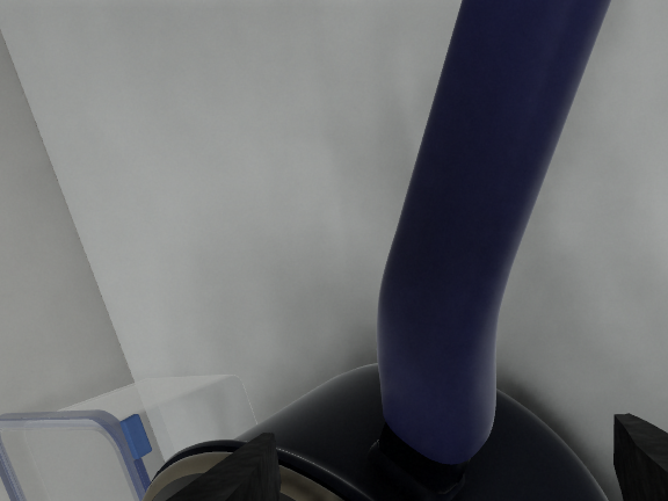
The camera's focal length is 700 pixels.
The side of the gripper that point (22, 292) is on is the left.
In the pointing direction, the distance still to close between the jaws and point (100, 8) is 0.22 m.
In the photo, point (100, 8) is found to the left of the gripper.
Projected onto the approach axis, the distance from the fingertips to point (22, 292) comes to 0.22 m.
Aligning the fingers with point (100, 8), as seen in the wrist camera, takes a vertical move of 0.08 m up.
